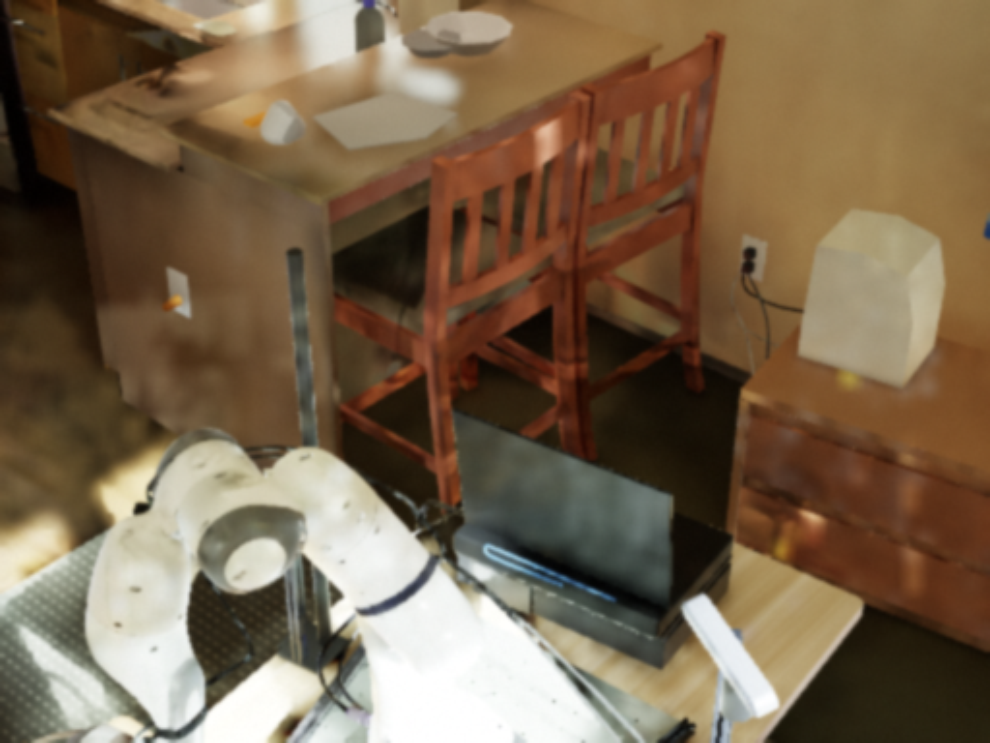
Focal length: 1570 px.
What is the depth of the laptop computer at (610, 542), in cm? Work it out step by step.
Physical span ≈ 40.8 cm
Edge pixels: (460, 476), (704, 584)
Span in the image = √((704 - 460)² + (584 - 476)²) = 267 px
Depth = focal length · physical span / span in the image = 1570 · 40.8 / 267 = 239.9 cm
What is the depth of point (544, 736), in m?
2.277
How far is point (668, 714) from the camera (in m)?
2.310
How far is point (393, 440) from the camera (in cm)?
371.9
